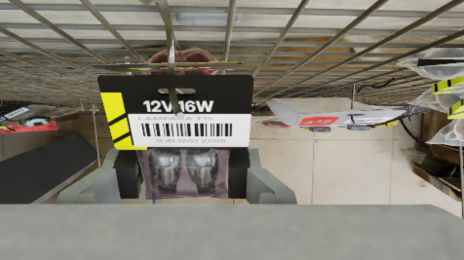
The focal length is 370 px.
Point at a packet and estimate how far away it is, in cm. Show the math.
Position in the image: (133, 126)
Endpoints: (112, 137), (249, 137)
Size in pixels = 249 - 112 = 137 px
Real size ≈ 5.8 cm
Depth = focal length * real size / size in pixels = 370 * 5.8 / 137 = 15.7 cm
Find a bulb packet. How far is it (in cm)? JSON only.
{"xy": [463, 60], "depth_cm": 14.9}
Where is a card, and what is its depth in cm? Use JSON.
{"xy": [281, 110], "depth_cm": 54.8}
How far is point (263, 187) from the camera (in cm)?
15.3
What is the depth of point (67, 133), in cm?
157.2
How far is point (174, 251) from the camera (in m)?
0.112
